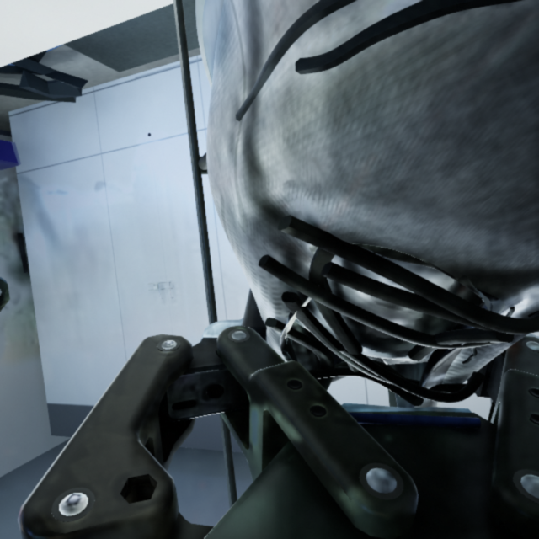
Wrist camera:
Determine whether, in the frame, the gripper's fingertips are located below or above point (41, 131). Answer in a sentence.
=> In the frame, the gripper's fingertips are below point (41, 131).
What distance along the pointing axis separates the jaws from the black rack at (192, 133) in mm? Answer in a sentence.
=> Along the gripper's pointing direction, the black rack at (192, 133) lies ahead of the fingertips by 198 mm.
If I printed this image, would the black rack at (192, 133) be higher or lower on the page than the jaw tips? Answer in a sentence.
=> In the image, the black rack at (192, 133) appears higher than the jaw tips.
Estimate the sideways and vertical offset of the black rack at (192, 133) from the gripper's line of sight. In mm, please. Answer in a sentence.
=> Pointing the fingers straight at the black rack at (192, 133) calls for a shift of 99 mm to the left and 47 mm up.
